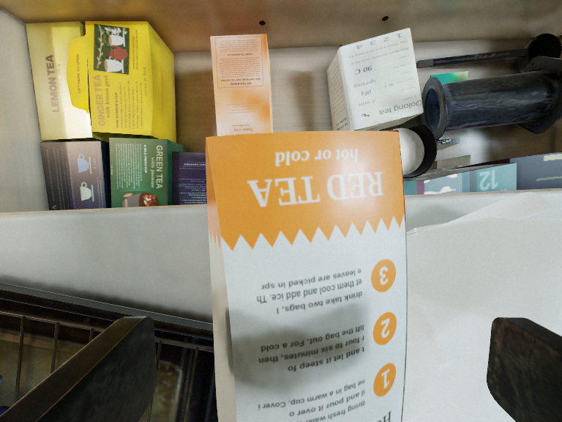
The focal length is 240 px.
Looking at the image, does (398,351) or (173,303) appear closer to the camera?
(398,351)

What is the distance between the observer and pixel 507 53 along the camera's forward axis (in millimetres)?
335

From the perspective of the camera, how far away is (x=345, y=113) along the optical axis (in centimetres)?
32.5

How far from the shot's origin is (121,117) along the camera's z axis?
29.2 centimetres

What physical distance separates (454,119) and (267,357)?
1.210ft

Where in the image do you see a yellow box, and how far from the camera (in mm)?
[123,100], 290 mm

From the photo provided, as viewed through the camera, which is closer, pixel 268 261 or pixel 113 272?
pixel 268 261

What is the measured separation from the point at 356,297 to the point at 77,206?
1.201 feet

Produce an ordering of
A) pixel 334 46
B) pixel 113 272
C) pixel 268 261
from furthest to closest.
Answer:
pixel 334 46 → pixel 113 272 → pixel 268 261

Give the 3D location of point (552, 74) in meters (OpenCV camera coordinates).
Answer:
(0.352, -0.177, 0.305)

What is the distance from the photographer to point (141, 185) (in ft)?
0.989

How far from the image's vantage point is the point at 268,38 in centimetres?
33.3

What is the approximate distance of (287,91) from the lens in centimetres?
36.2

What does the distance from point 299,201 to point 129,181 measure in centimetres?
30.5

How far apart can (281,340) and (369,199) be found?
0.054m

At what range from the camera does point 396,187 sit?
85mm

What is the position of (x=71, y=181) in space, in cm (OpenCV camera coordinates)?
(-26.7, -3.8, 30.0)

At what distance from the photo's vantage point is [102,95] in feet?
0.947
